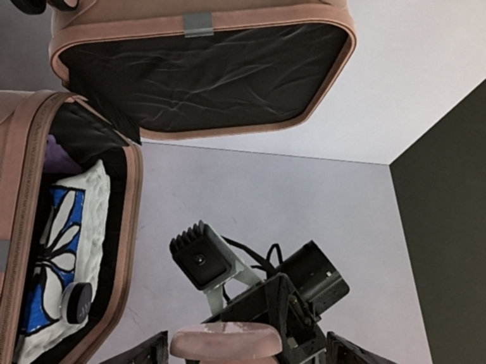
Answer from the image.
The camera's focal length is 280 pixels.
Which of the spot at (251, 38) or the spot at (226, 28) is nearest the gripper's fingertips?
The spot at (226, 28).
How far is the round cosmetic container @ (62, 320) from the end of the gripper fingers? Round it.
39 centimetres.
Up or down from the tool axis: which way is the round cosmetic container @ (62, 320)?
Down.
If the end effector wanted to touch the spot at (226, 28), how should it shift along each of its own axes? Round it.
Left by 2 centimetres; up by 24 centimetres; forward by 17 centimetres.
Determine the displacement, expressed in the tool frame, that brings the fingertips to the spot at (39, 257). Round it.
Left by 28 centimetres; down by 4 centimetres; forward by 22 centimetres.
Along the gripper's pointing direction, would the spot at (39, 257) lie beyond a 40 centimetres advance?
Nope.
